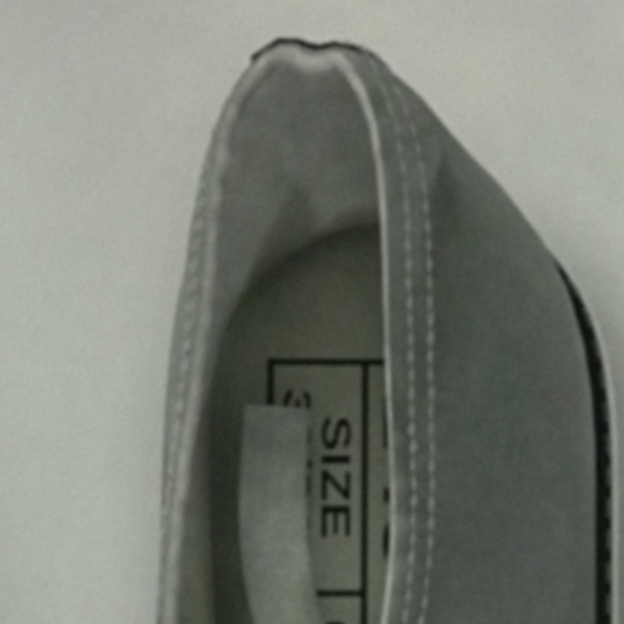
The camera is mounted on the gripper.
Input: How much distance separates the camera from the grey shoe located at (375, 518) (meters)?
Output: 0.156
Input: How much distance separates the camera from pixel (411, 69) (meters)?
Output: 0.190
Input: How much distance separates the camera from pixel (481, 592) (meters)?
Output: 0.123
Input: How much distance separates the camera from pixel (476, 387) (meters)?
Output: 0.119
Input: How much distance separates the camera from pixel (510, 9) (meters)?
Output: 0.190
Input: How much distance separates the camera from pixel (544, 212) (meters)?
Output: 0.182
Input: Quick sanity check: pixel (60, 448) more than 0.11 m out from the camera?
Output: yes
